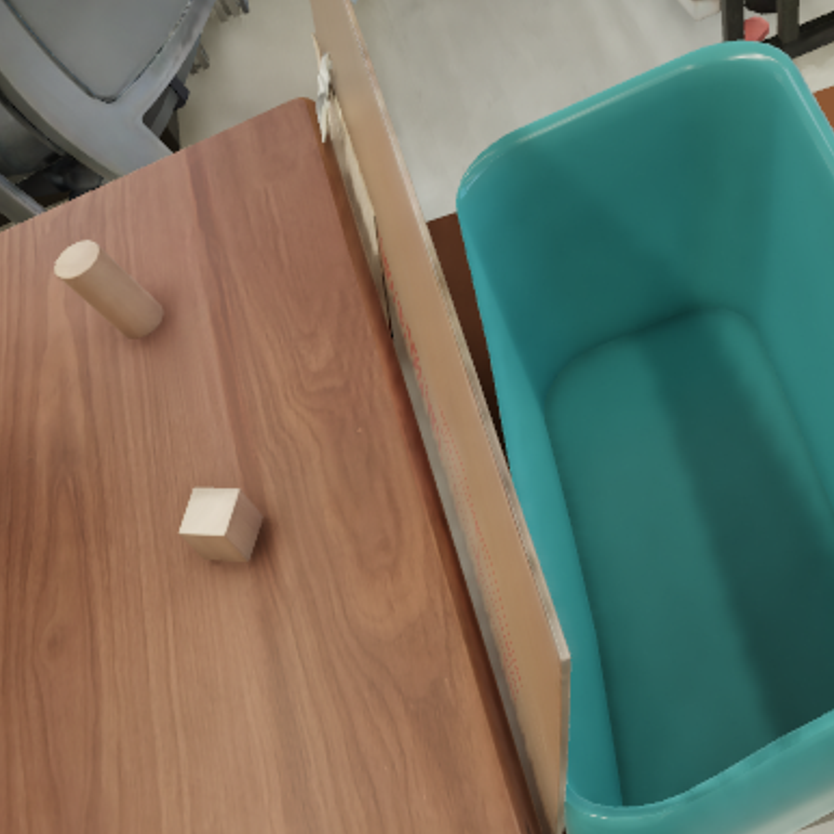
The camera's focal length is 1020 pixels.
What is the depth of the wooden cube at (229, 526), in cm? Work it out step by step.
Physical size ~ 4.0 cm
Endpoints: (185, 512), (257, 535)
Apparent size = sqrt((257 - 185)**2 + (535 - 512)**2) = 76 px
Distance = focal length * physical size / apparent size = 1020 * 4.0 / 76 = 53.7 cm
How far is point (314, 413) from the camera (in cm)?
58.7
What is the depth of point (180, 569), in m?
0.56
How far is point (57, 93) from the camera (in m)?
1.14
